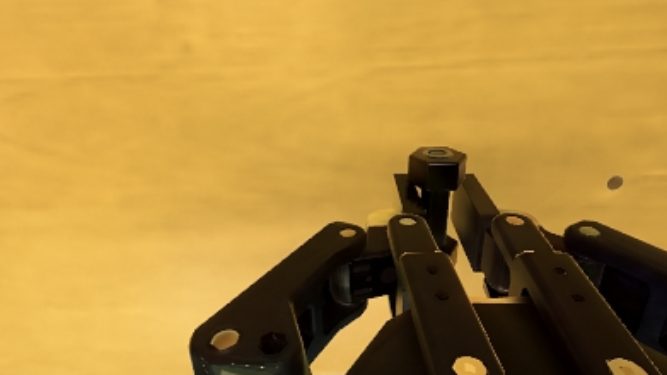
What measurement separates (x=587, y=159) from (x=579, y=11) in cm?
8.3

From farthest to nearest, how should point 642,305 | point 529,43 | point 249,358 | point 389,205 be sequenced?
1. point 389,205
2. point 529,43
3. point 642,305
4. point 249,358

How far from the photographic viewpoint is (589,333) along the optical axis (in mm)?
78

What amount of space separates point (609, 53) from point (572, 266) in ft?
0.570

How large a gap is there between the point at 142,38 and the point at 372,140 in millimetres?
130

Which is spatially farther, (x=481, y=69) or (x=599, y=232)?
(x=481, y=69)

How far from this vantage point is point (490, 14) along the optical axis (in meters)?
0.208

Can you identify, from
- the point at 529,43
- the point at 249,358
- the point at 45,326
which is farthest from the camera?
the point at 45,326

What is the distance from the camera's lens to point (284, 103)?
0.224m

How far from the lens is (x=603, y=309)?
8.3 centimetres

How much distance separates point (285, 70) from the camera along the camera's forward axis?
8.54 inches

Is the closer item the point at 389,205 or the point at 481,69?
the point at 481,69

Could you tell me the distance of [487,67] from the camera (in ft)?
0.718

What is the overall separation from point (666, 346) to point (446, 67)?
15.5 centimetres

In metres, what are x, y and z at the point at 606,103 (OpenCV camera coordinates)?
(0.148, -0.046, 0.229)

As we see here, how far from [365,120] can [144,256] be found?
16.3 centimetres

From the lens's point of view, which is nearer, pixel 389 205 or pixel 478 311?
pixel 478 311

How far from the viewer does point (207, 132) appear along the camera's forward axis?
230 mm

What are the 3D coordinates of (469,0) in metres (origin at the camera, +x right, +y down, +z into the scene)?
(0.067, -0.092, 0.205)

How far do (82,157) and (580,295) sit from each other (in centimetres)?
24.6

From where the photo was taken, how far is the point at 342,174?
24.3 centimetres

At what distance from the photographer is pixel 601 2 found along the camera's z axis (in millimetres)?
207

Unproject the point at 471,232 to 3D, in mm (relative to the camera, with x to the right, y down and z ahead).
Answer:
(47, 15, 143)
